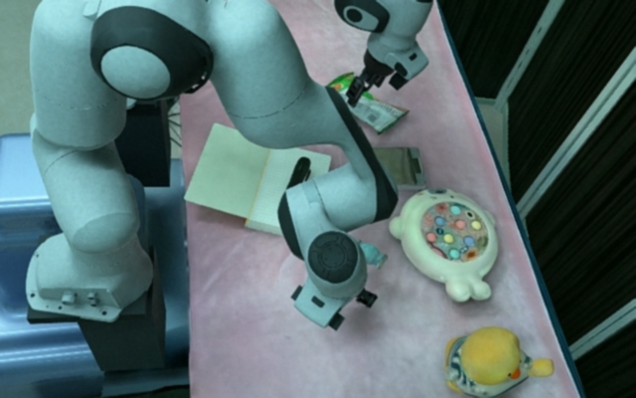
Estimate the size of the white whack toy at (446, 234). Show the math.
Physical size ≈ 22.4 cm
Opposite edges: (407, 200), (488, 271)
Size in the image = √((488 - 407)² + (271 - 200)²) = 108 px
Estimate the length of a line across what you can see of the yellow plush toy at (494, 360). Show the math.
Physical size ≈ 12.0 cm
Opposite edges: (482, 327), (507, 391)
Size in the image = √((507 - 482)² + (391 - 327)²) = 69 px
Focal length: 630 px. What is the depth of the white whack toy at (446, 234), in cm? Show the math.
Distance = focal length · physical size / size in the image = 630 · 22.4 / 108 = 130.7 cm
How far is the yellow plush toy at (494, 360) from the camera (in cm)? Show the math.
Distance = focal length · physical size / size in the image = 630 · 12.0 / 69 = 109.6 cm
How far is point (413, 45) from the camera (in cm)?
127.9
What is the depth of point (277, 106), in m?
0.72
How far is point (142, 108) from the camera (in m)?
1.42
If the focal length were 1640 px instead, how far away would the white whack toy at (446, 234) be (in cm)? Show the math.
Distance = focal length · physical size / size in the image = 1640 · 22.4 / 108 = 340.1 cm
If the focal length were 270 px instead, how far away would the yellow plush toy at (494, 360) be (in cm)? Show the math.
Distance = focal length · physical size / size in the image = 270 · 12.0 / 69 = 47.0 cm
